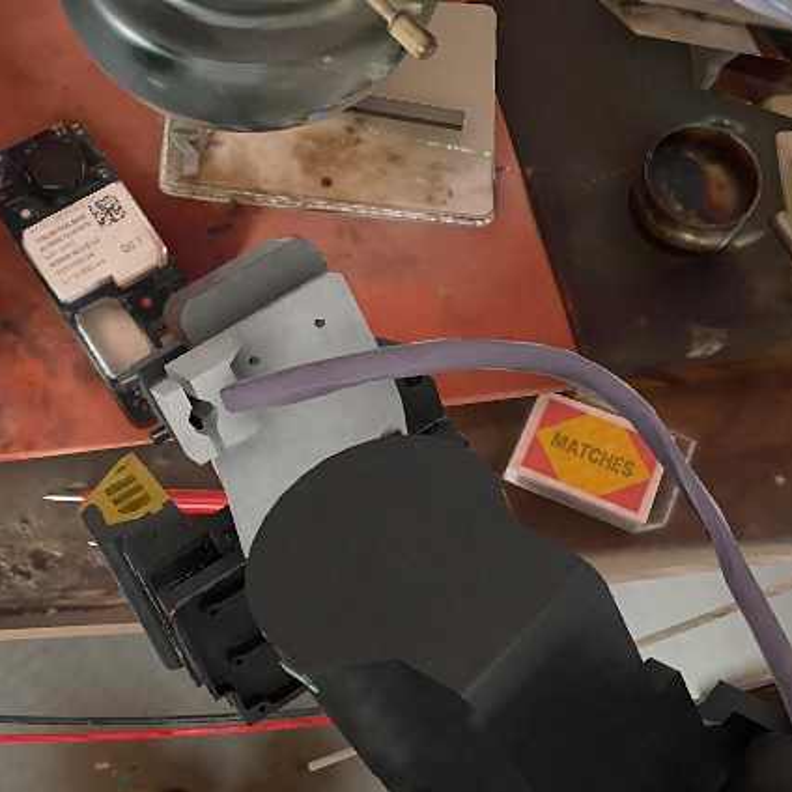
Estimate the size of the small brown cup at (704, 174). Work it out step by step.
Real span ≈ 4.8 cm
Opposite edges: (655, 248), (732, 133)
Apparent span = √((732 - 655)² + (248 - 133)²) = 138 px
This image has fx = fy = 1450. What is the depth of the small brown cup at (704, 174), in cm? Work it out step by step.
Depth = focal length × real span / apparent span = 1450 × 4.8 / 138 = 50.4 cm
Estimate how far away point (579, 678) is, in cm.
27.7
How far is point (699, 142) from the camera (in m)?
0.533
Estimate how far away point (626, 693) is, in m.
0.290
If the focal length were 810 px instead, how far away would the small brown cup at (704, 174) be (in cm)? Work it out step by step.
Depth = focal length × real span / apparent span = 810 × 4.8 / 138 = 28.2 cm
